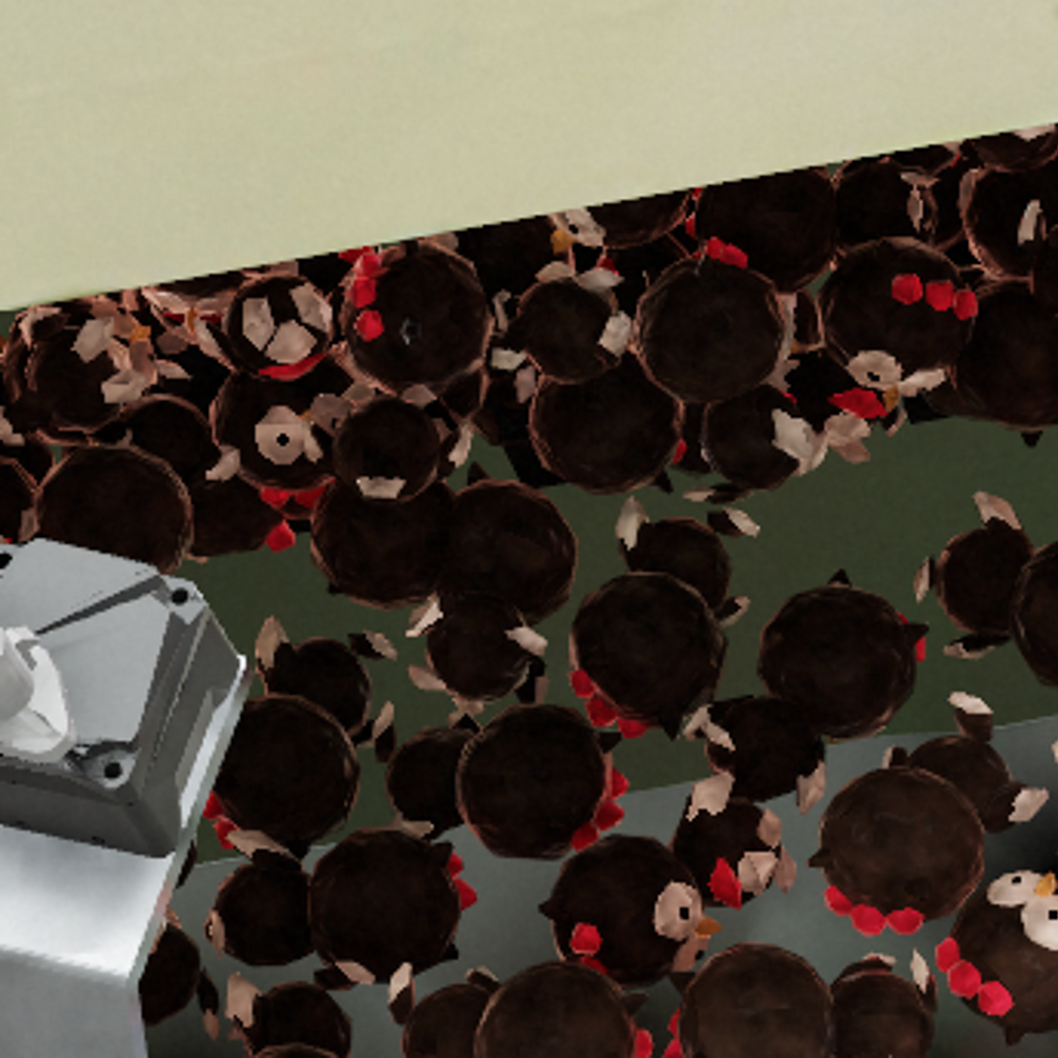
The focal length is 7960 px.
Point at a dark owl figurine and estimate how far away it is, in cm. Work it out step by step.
Location: (638, 625)
Edge pixels: (590, 592), (728, 640)
Span in the image = sqrt((728 - 590)^2 + (640 - 592)^2) = 146 px
True span: about 2.1 cm
Depth = focal length * true span / span in the image = 7960 * 2.1 / 146 = 114.5 cm
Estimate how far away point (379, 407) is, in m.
1.158
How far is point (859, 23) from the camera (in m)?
0.940
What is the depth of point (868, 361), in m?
1.163
